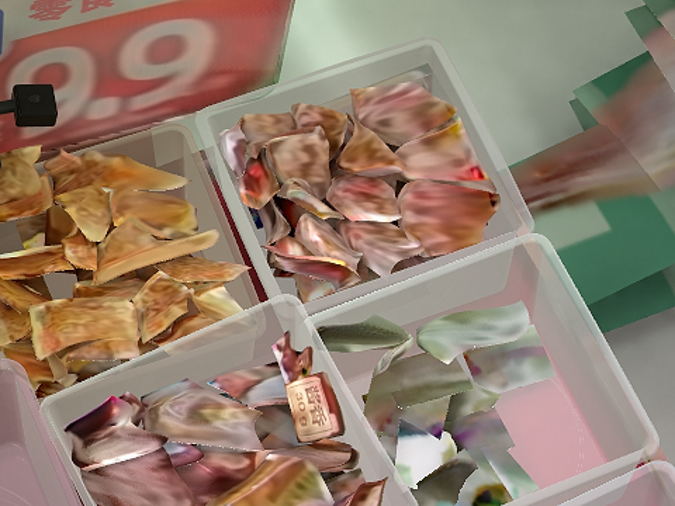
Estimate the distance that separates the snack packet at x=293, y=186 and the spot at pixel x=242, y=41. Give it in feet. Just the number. 0.6
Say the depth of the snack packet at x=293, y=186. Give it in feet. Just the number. 8.4
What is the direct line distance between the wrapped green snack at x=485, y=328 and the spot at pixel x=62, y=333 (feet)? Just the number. 1.5
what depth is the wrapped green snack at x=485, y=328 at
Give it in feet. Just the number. 8.3
